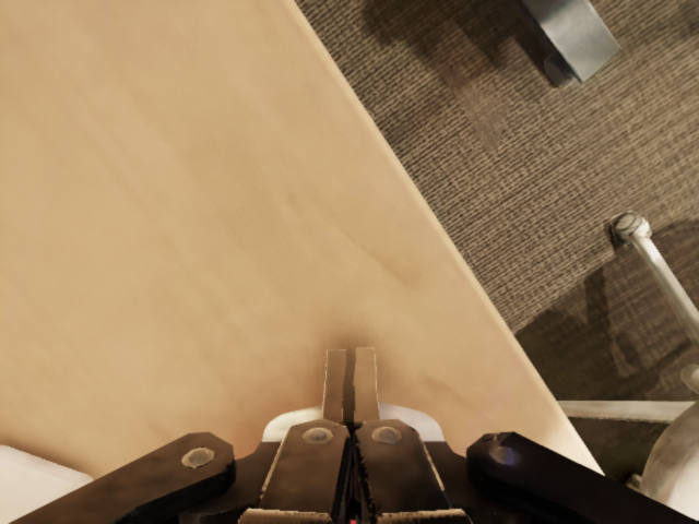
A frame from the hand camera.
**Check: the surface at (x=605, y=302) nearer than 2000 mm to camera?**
yes

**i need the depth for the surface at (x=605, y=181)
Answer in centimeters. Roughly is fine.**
Close to 88 cm.

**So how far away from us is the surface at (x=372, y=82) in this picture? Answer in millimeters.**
Around 837 mm.

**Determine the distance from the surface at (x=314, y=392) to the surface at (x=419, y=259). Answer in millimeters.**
It comes to 50 mm.

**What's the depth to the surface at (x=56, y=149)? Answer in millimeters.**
It's roughly 120 mm from the lens.

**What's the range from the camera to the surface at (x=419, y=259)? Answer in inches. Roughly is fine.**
5 in.

